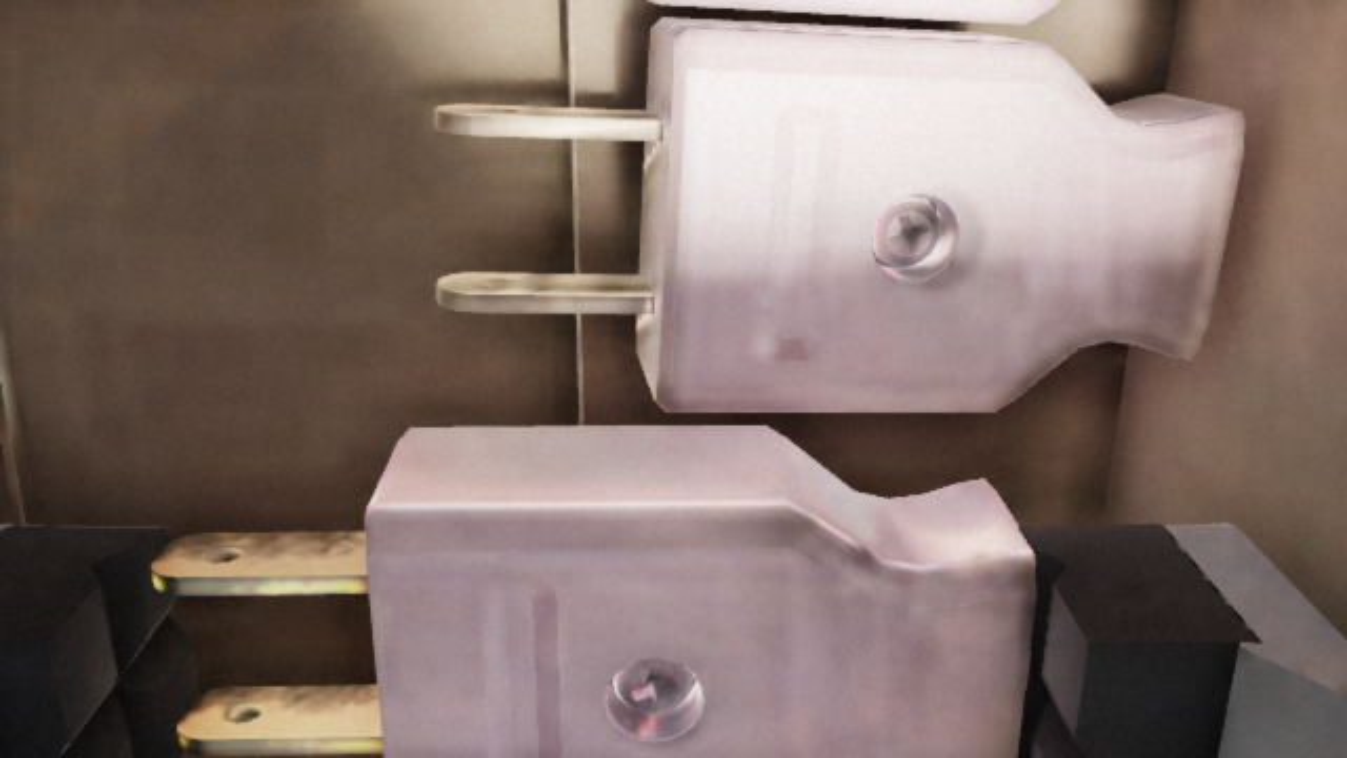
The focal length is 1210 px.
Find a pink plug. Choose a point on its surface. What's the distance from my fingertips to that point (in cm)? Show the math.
Where the fingertips would meet: at (592, 604), depth ≈ 8.7 cm
Pink plug: at (733, 548), depth ≈ 7.4 cm
Forward = object depth − fingertip depth = 7.4 − 8.7 = -1.3 cm
Right of the fingertips ≈ 1.0 cm
Down from the fingertips ≈ -0.6 cm
Straight-line distance = √(forward² + right² + down²) = √((-1.3)² + 1.0² + (-0.6)²) = 1.7 cm
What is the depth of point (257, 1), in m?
0.09
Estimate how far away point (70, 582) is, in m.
0.07
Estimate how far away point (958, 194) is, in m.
0.09
